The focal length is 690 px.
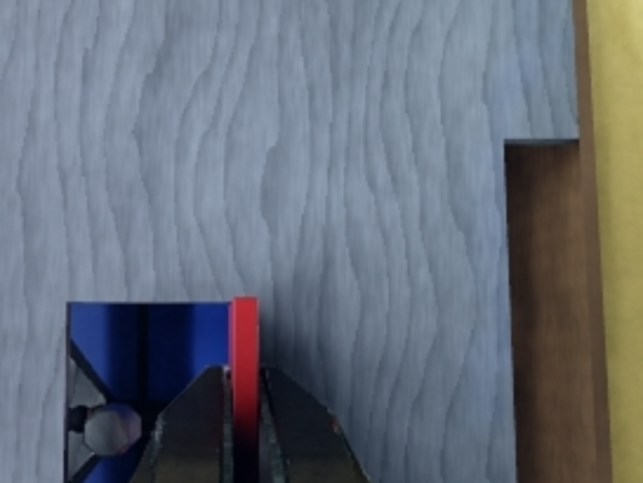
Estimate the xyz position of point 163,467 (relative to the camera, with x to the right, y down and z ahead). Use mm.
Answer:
(-16, 24, 70)

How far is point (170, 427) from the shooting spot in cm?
7.8

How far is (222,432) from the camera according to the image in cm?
7.9

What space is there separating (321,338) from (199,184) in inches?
1.31

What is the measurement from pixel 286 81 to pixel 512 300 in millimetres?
75

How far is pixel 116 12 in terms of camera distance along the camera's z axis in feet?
0.39

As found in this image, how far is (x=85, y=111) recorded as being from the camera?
115 mm

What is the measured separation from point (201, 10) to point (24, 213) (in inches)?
1.84

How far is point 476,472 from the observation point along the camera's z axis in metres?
0.12

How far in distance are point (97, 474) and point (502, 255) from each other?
9.3 centimetres

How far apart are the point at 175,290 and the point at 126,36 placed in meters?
0.04

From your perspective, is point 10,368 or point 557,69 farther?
point 557,69

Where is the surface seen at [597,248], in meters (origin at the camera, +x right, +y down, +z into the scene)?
(0.047, 0.001, 0.128)

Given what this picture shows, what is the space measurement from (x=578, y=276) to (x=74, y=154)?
0.09 meters

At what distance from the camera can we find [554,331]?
140mm

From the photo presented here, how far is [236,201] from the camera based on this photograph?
0.386 ft

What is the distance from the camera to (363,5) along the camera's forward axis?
0.13 metres

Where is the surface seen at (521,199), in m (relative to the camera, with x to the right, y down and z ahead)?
(0.042, -0.009, 0.157)

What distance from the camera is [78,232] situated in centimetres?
11.2
